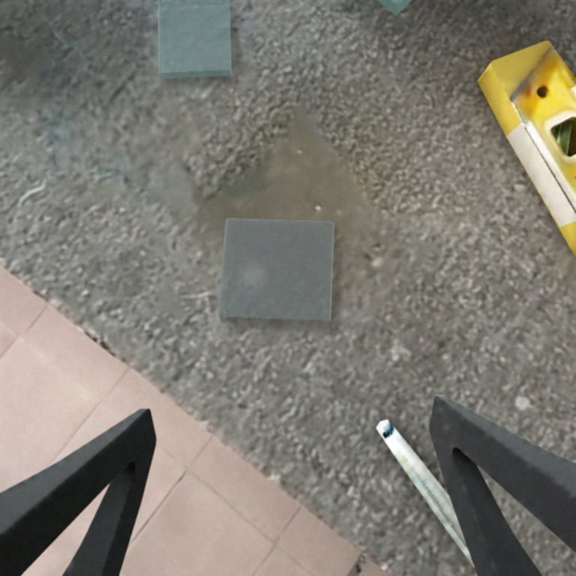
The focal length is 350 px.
what's the real distance the glass square located at <287, 253> to the spot at pixel <2, 118>
Roughly is fine.
8 inches
Depth reading at the glass square located at <287, 253>? Roughly is fine.
8 inches
How much distance lies between the spot at pixel <4, 79> and the spot at pixel <391, 461>, point to point? Roughly is fine.
14 inches
What depth does the camera see the spot at pixel <391, 461> at? Roughly is fine.
8 inches
Find the distance between the spot at pixel <2, 118> and the camera. Roughly is fine.
9 inches
What's the depth of the spot at pixel <255, 325> in this frame? Roughly is fine.
8 inches
What is the distance between the camera and the spot at pixel <400, 106>? Roughly is fine.
9 inches
please estimate depth for the spot at pixel <4, 79>
Roughly is fine.
9 inches
